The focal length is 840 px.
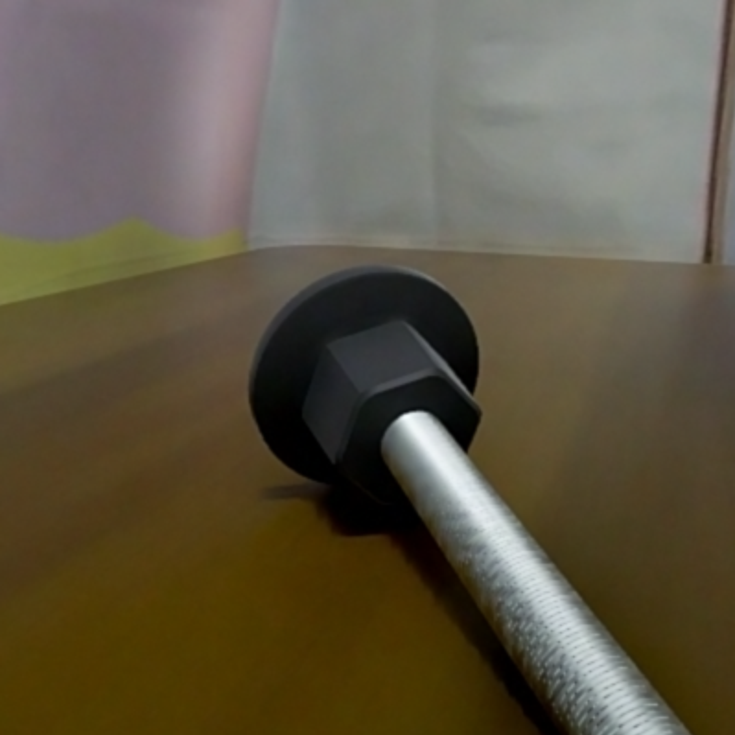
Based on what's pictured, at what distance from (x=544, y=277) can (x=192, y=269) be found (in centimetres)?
17.0

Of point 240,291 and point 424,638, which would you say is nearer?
point 424,638

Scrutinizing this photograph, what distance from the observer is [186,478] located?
0.490 ft

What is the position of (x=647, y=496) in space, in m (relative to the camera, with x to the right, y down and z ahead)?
(0.048, 0.022, 0.142)

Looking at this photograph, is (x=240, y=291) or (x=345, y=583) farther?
(x=240, y=291)

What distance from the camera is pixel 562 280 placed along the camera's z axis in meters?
0.387

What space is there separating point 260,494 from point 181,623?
40 millimetres

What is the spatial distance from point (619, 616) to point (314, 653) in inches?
1.53

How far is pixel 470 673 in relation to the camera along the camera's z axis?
0.093m

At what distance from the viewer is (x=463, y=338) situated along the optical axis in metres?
0.139

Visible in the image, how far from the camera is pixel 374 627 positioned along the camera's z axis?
0.336 ft

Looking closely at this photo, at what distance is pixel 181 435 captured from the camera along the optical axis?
0.172m

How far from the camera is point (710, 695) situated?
8.9 cm

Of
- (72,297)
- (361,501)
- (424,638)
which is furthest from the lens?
(72,297)

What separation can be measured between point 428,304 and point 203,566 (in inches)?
2.06

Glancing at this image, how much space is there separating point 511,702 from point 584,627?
0.042 ft

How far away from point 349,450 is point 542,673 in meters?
0.046

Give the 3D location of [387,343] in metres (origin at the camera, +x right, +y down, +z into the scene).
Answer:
(0.003, -0.004, 0.126)

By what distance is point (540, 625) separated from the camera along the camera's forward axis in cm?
8.4

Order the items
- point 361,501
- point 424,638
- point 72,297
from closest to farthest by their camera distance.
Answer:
point 424,638
point 361,501
point 72,297

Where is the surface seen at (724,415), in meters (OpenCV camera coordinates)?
(0.081, 0.011, 0.187)

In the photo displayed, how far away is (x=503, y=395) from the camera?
0.201 meters
